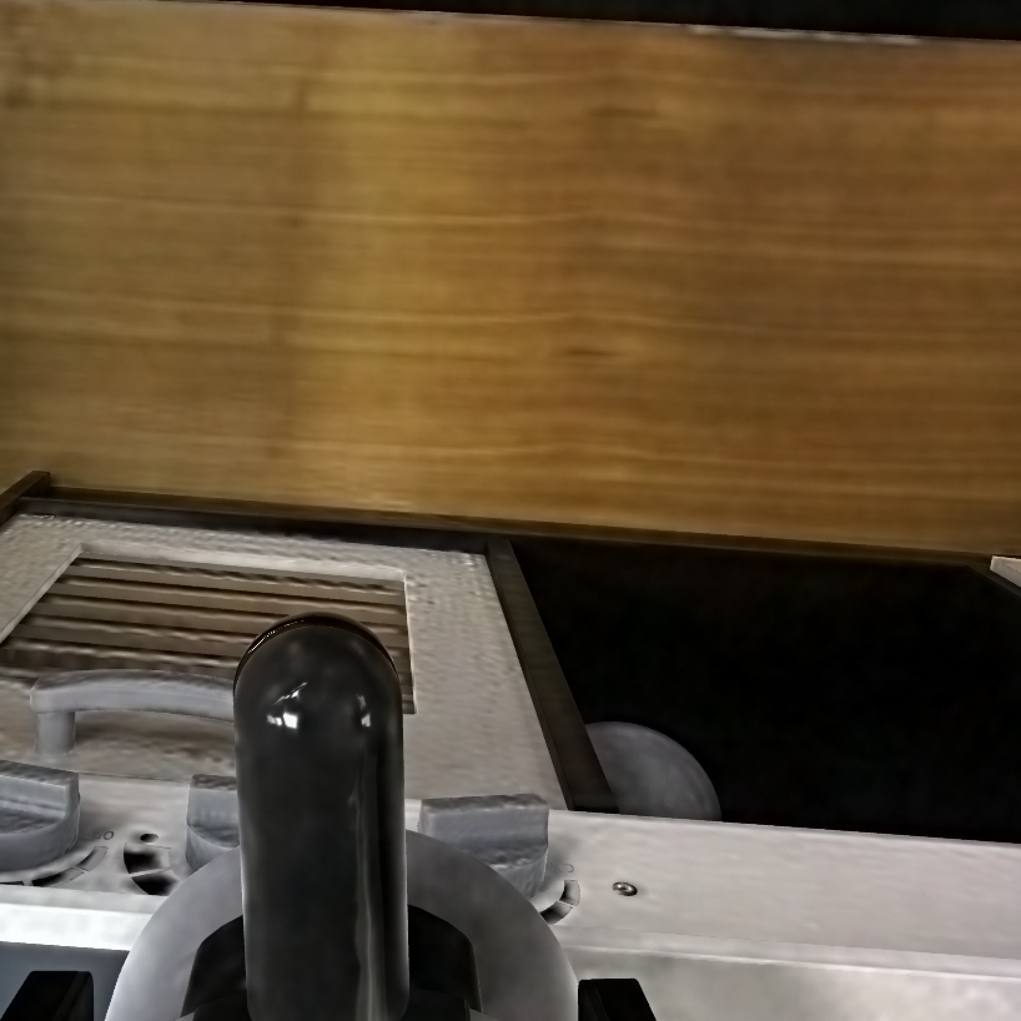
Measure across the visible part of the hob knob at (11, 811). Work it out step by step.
Physical span ≈ 3.1 cm
Opposite edges: (6, 870), (17, 762)
Span in the image = √((17 − 6)² + (870 − 762)²) = 109 px
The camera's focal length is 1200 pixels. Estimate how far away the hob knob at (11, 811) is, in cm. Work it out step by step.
Distance from the camera = focal length × physical span ÷ span in the image = 1200 × 3.1 ÷ 109 = 34.1 cm
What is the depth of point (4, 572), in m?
0.621
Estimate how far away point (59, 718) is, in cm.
42.3
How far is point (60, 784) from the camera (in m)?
0.352
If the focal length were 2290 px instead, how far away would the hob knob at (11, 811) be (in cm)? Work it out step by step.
Distance from the camera = focal length × physical span ÷ span in the image = 2290 × 3.1 ÷ 109 = 65.1 cm
